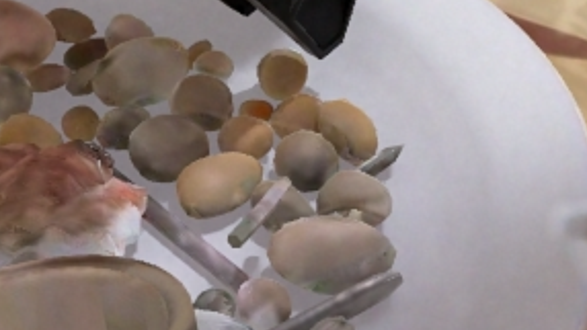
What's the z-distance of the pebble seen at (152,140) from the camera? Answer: 208 mm
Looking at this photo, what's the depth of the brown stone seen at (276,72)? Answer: 224 mm
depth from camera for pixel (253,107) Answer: 220 mm
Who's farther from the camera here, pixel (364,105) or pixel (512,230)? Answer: Pixel (364,105)
